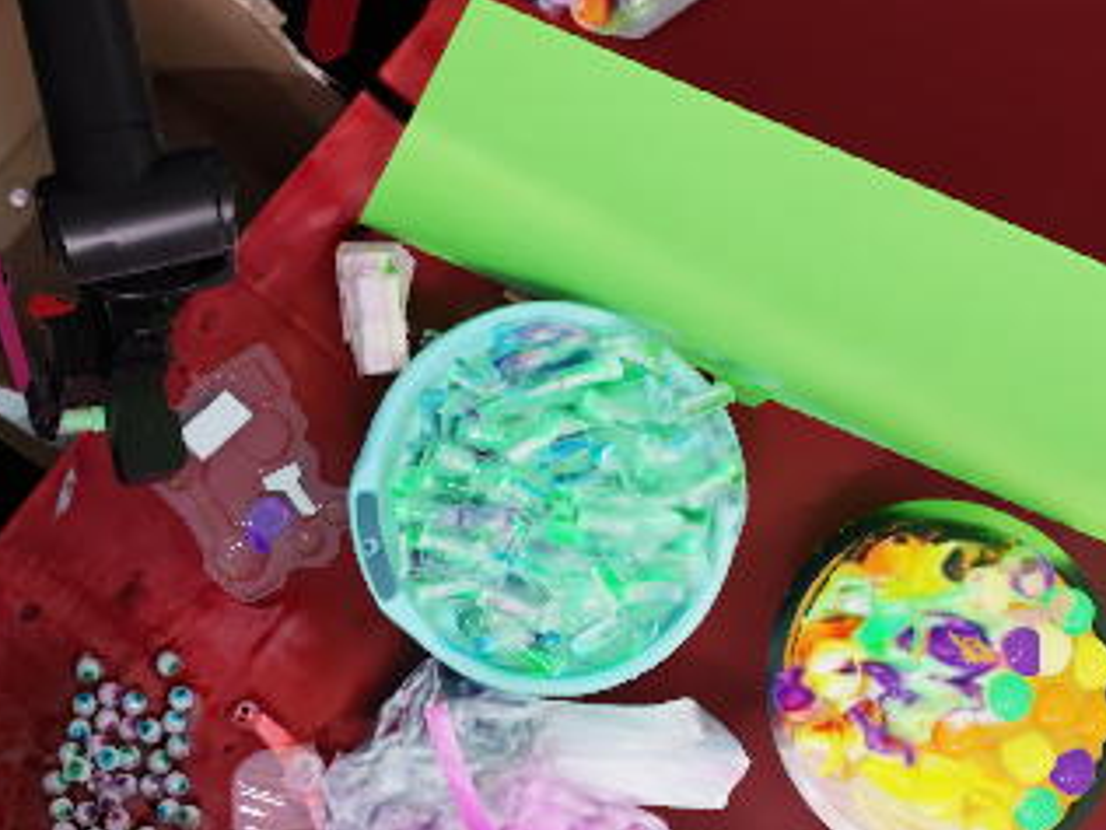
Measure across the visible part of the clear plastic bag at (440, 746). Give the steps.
Physical size ~ 37.3 cm
Edges: (238, 767), (711, 718)
Size in the image = sqrt((711 - 238)**2 + (767 - 718)**2) = 476 px
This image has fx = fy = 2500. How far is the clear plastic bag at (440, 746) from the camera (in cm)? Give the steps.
Distance from the camera = focal length * physical size / size in the image = 2500 * 37.3 / 476 = 195.9 cm
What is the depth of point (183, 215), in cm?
165.1
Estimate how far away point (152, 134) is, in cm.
167.4
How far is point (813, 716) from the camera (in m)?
1.953
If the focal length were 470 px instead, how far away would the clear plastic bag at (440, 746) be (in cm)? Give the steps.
Distance from the camera = focal length * physical size / size in the image = 470 * 37.3 / 476 = 36.8 cm
